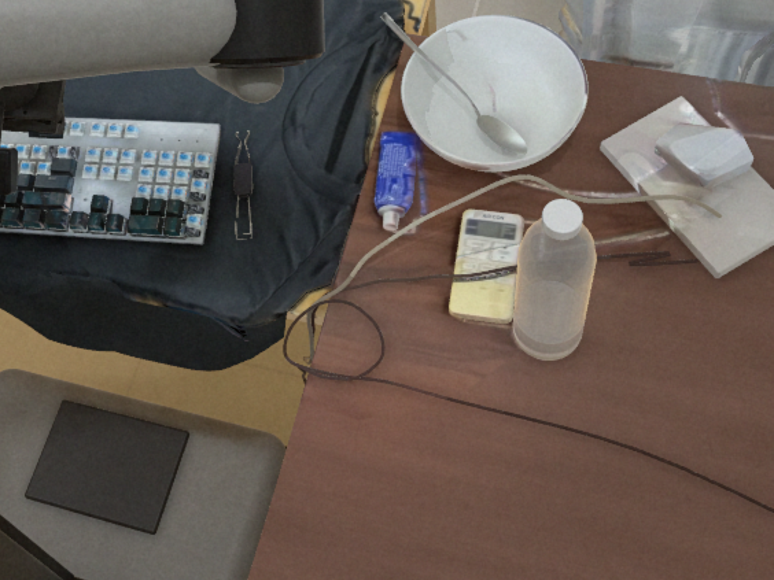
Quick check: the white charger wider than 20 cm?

no

